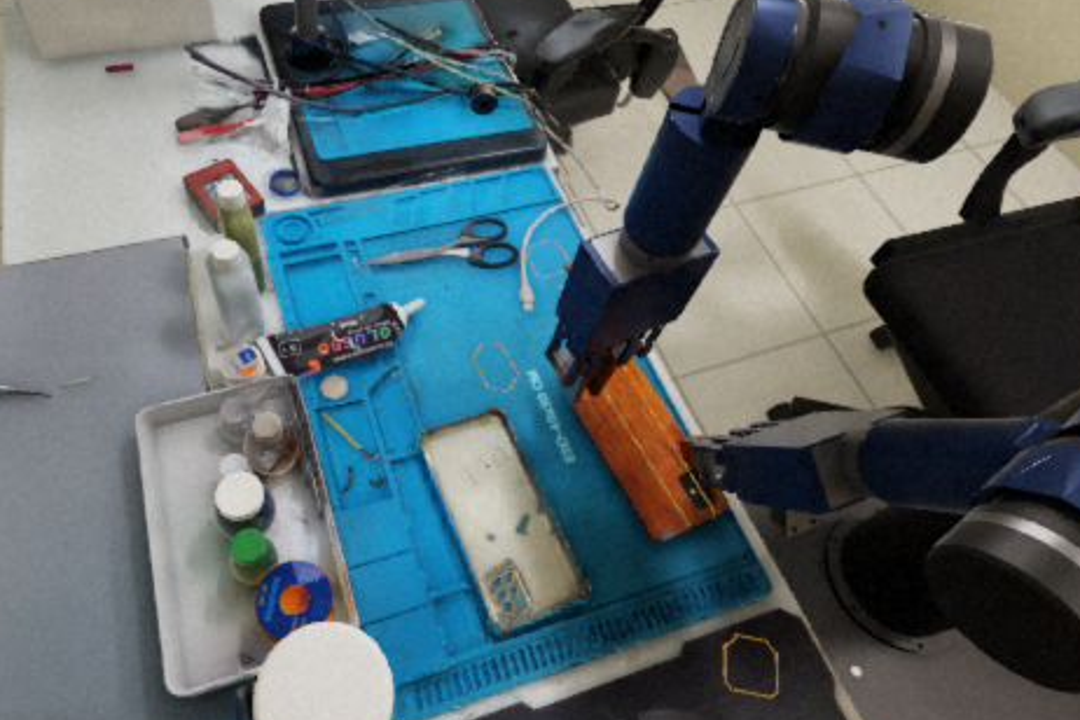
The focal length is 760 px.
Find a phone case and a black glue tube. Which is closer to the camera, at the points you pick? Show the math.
Phone case: at (520, 531), depth ≈ 59.4 cm
Black glue tube: at (302, 356), depth ≈ 65.7 cm
Depths: 59.4 < 65.7
Answer: phone case
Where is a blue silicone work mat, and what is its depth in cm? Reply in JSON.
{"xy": [398, 590], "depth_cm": 55.8}
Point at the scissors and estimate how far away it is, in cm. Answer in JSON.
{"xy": [466, 239], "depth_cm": 75.2}
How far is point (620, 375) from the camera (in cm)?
67.3
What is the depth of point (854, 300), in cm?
181.6
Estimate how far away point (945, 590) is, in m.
0.30
